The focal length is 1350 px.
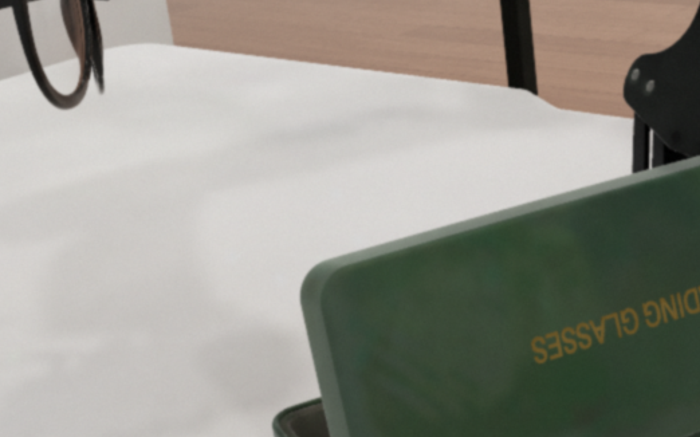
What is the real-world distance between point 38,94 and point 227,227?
355 mm

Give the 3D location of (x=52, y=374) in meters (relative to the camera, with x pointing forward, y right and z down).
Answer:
(0.509, -0.111, 0.058)

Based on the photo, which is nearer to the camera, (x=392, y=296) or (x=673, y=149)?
(x=392, y=296)

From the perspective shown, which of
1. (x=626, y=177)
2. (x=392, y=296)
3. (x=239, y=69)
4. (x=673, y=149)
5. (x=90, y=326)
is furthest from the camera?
(x=239, y=69)

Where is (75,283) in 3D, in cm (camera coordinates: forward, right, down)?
(59.2, -12.0, 2.8)

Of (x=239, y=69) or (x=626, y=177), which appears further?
(x=239, y=69)

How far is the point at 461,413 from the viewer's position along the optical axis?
0.32 metres

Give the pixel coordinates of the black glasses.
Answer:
(71, 34)

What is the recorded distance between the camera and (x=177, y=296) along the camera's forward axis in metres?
0.56

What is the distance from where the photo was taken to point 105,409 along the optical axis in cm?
47.6

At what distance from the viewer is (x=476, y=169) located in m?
0.67

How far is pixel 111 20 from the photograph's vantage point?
7.379ft

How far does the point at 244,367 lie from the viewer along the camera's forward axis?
0.49 meters

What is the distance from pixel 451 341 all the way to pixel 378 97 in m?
0.51

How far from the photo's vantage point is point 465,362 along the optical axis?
0.32m

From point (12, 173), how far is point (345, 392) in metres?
0.49

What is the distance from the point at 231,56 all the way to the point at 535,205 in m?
0.66

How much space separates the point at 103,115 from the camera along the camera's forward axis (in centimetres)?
85.9
